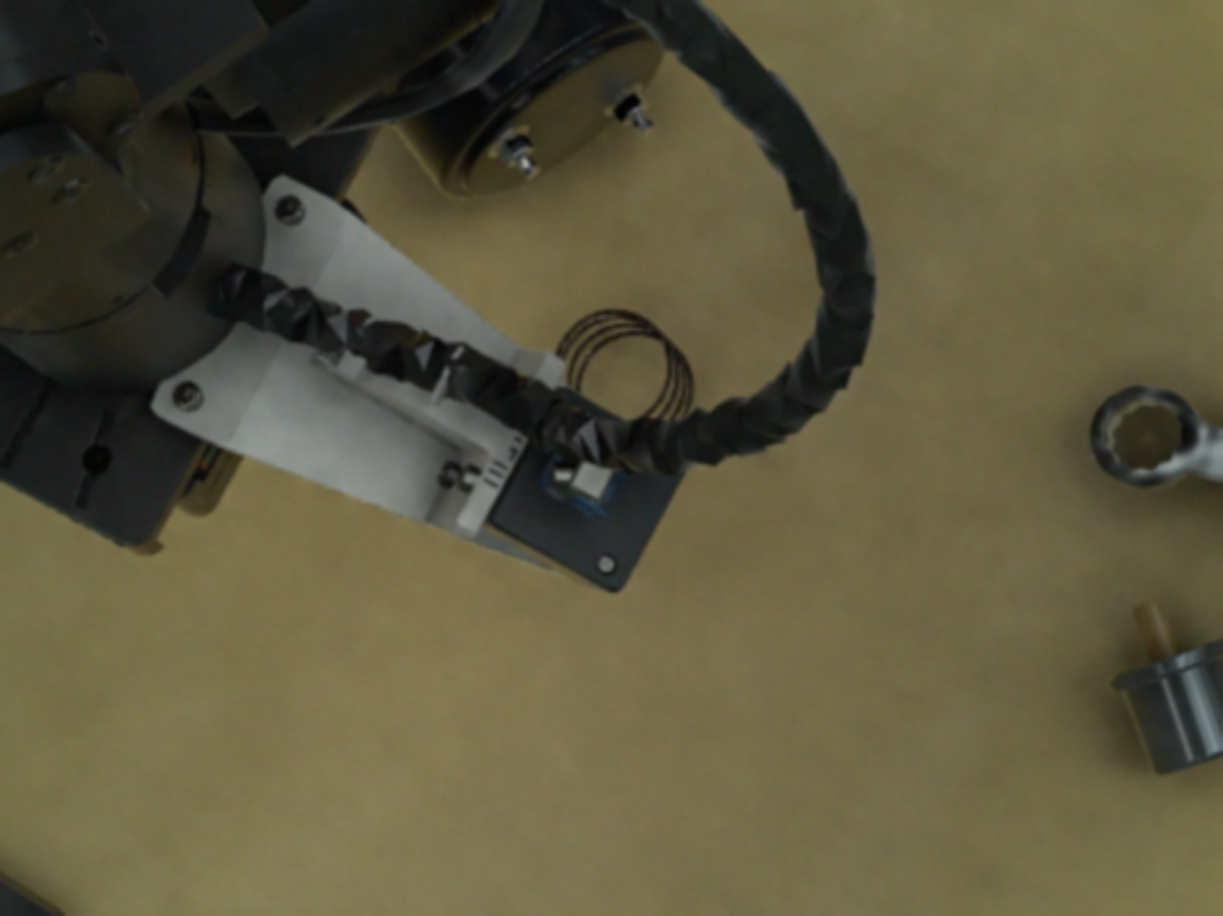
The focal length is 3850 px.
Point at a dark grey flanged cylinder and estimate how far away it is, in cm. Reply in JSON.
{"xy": [1189, 710], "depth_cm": 82.1}
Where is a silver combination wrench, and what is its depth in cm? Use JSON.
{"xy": [1203, 441], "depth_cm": 83.8}
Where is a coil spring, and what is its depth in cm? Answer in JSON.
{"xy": [641, 322], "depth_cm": 85.9}
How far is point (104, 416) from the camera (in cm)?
73.0
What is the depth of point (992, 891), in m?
0.848
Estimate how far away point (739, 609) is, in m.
0.868
